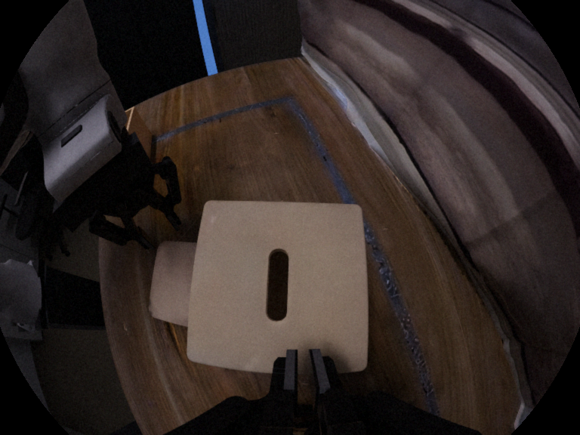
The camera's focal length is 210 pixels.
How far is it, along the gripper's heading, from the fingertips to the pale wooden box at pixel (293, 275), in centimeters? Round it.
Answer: 6 cm
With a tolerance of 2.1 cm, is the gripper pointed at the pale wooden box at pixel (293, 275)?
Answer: nope
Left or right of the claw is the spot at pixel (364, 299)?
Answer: right
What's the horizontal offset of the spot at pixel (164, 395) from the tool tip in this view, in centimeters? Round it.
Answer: 19 cm to the left
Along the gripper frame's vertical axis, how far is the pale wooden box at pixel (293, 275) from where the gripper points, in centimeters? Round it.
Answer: 4 cm up
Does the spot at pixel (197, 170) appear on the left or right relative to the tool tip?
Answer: left
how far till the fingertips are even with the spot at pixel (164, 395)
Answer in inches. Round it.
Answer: 3 in
